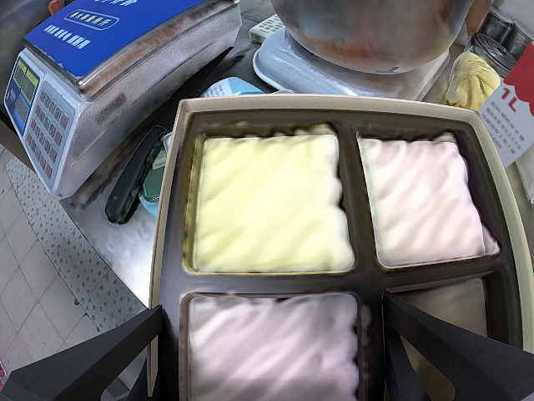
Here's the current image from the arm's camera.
Before approaching the long black utensil at 158,129, the arm must first move 127 millimeters to the left and 50 millimeters up.
The depth at the long black utensil at 158,129 is 285 millimeters.
